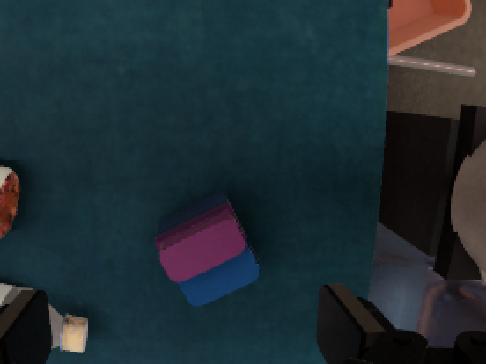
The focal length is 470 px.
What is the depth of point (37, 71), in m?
0.39
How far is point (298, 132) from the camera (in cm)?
40.5
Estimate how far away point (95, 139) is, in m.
0.40
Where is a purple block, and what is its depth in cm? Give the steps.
Pixel: (194, 245)
Edges: (160, 262), (239, 225)
Span in the image = √((239 − 160)² + (262 − 225)²) = 87 px
Actual span ≈ 6.4 cm
Distance from the camera = focal length × actual span ÷ span in the image = 470 × 6.4 ÷ 87 = 34.6 cm
